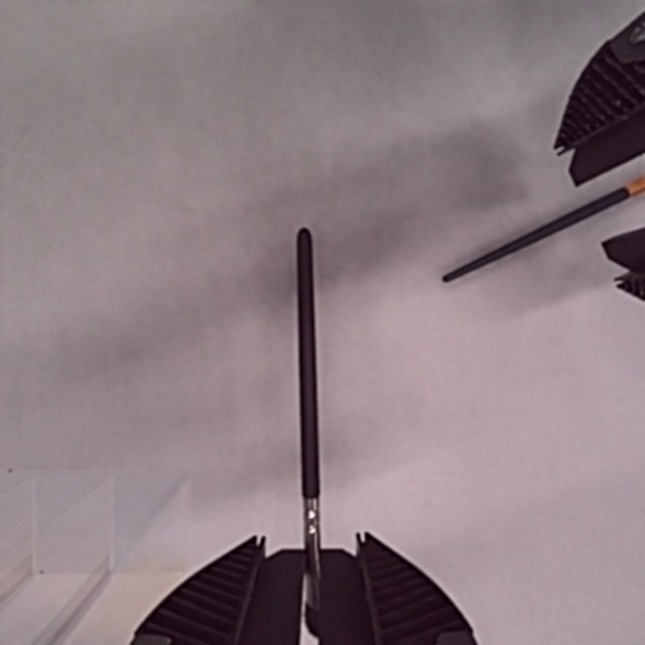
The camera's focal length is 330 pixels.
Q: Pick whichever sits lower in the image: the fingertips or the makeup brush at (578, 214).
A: The fingertips
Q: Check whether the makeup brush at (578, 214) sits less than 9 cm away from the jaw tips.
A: No
